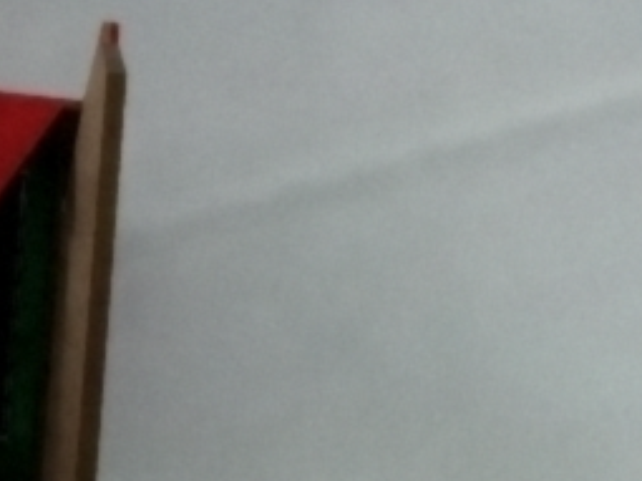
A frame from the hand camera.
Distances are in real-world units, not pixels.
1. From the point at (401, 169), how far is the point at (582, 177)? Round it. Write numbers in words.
Seven centimetres.
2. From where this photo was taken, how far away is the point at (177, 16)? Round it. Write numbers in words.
Forty centimetres.
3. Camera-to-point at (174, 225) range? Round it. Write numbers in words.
Forty centimetres.
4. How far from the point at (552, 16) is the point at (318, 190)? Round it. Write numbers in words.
Eleven centimetres.
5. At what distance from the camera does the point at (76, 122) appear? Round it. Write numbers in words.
Twenty-four centimetres.
